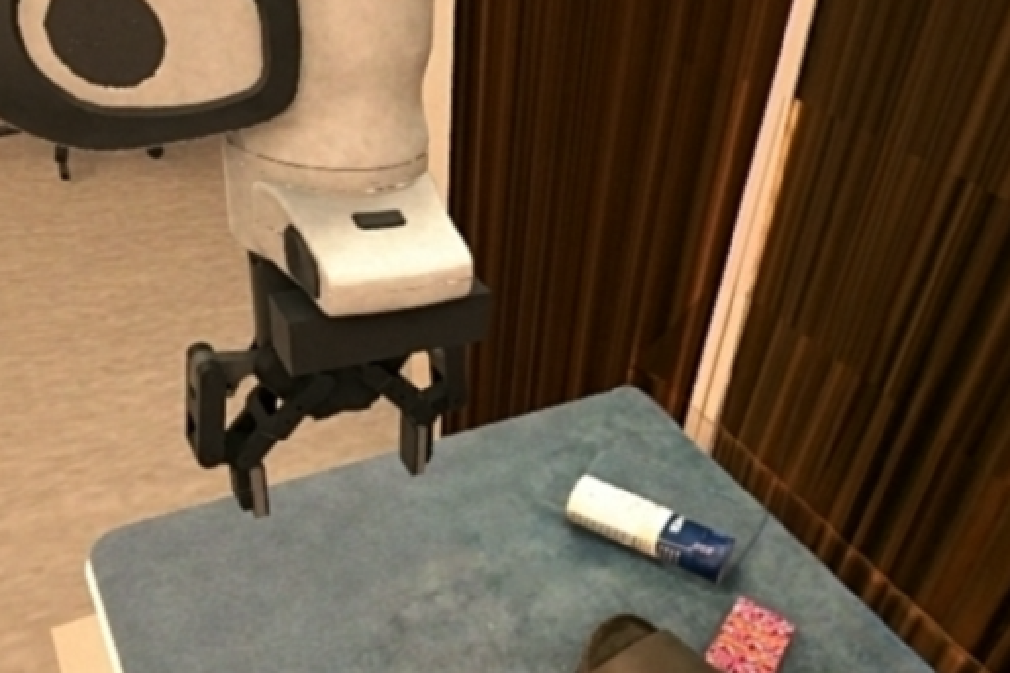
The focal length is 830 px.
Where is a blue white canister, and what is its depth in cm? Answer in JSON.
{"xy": [636, 517], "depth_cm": 86.8}
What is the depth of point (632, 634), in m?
0.779
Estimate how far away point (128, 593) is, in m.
0.754
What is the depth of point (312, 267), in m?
0.326
